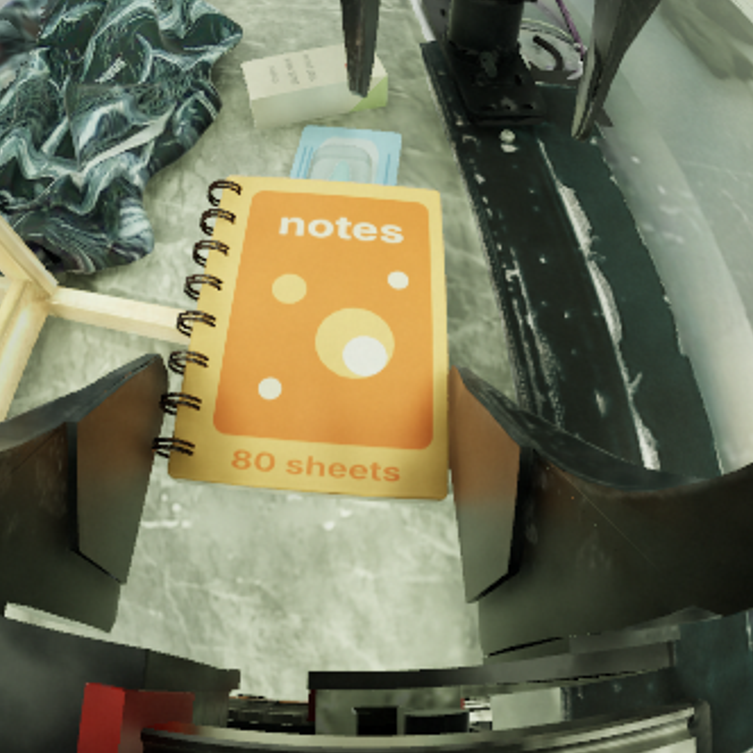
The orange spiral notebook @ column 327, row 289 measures 8.0cm across.
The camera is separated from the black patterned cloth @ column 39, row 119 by 35.9cm.
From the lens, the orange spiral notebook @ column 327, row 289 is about 16.0cm away.
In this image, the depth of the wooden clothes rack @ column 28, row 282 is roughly 29.5cm.
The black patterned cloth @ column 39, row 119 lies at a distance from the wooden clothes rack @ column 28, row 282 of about 16.0cm.
